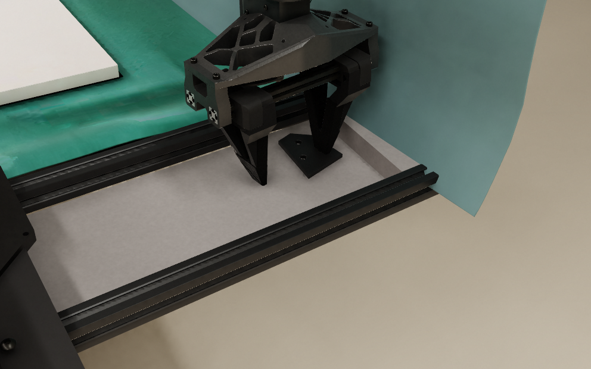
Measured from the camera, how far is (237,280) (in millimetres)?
505

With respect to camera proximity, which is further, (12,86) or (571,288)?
(571,288)

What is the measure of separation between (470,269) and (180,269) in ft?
3.96

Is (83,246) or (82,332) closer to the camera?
(82,332)

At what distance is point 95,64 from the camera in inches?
27.64

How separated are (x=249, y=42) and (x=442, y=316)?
1069 mm

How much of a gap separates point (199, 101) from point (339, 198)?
123 mm

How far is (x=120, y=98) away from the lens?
2.248 ft

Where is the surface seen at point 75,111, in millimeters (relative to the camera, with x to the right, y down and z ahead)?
(-193, -64, 665)

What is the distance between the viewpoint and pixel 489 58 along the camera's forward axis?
0.52 metres

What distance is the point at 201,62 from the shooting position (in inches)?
20.78

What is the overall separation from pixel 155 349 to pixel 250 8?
988 millimetres

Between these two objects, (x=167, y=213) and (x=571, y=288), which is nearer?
(x=167, y=213)

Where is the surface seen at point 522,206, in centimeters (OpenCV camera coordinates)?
(54.1, 5.2, 178.7)

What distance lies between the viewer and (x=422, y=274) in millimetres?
1589

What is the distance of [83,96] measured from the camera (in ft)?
2.25

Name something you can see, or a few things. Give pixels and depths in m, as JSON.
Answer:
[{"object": "bracket plate", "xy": [304, 149], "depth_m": 0.633}]

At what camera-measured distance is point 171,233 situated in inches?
21.57
